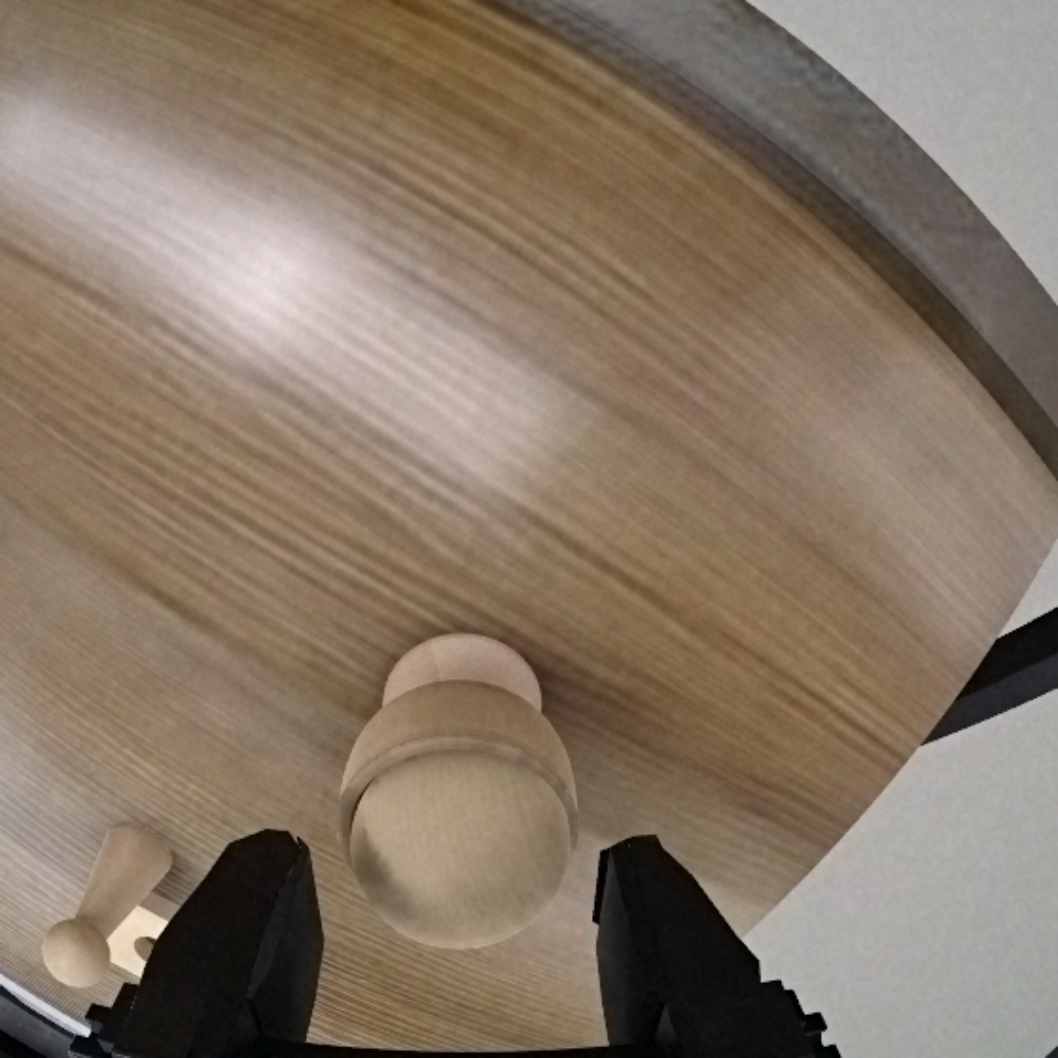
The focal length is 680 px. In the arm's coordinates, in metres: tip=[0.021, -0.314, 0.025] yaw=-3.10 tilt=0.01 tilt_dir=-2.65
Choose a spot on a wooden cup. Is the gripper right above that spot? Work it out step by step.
Wooden cup: pixel (455, 676)
Spot straight below the gripper: (461, 779)
Error right in the image: about -0.001 m
Error up in the image: about 0.013 m
Image right, in the arm's axes = (cos(yaw), sin(yaw)) = (cos(-3.10), sin(-3.10)) = (-0.999, -0.042)
Image up, in the arm's axes = (-sin(yaw), cos(yaw)) = (0.042, -0.999)
Move = error right * image right + error up * image up = -0.001 * (-0.999, -0.042) + 0.013 * (0.042, -0.999) = (0.002, -0.013) m
Target = tip + move = (0.021, -0.314) + (0.002, -0.013) = (0.023, -0.327) m
Length of the move = sqrt(0.002^2 + (-0.013)^2) = 0.013 m
Lined up (within 0.02 m)? 0.013 < 0.02, so yes
